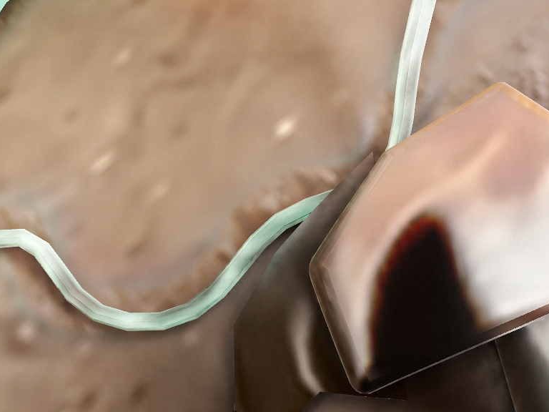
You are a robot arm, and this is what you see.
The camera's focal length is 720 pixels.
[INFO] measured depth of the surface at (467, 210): 138 millimeters.
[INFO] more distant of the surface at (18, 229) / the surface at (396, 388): The surface at (18, 229).
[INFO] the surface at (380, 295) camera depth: 134 millimeters.
